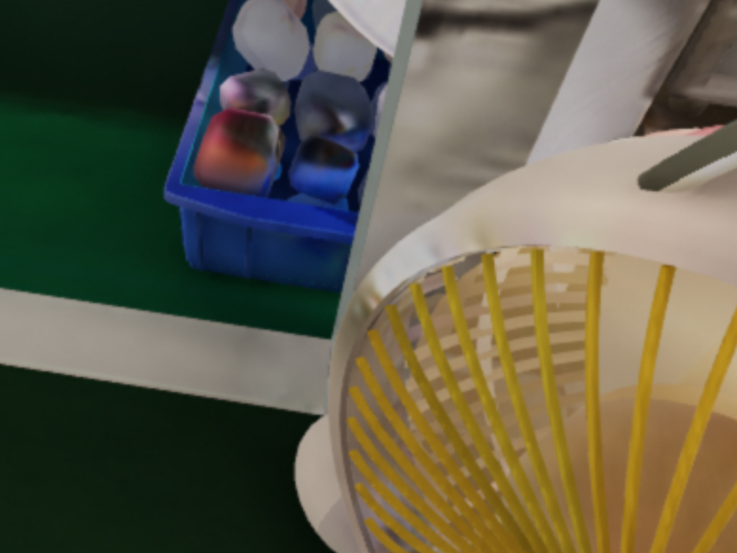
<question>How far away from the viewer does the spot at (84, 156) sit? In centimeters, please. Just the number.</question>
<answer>41.0</answer>
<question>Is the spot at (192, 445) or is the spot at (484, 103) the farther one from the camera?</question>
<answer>spot at (192, 445)</answer>
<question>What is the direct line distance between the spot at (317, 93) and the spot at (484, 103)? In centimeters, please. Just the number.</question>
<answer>16.9</answer>
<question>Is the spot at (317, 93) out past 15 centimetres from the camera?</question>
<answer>yes</answer>
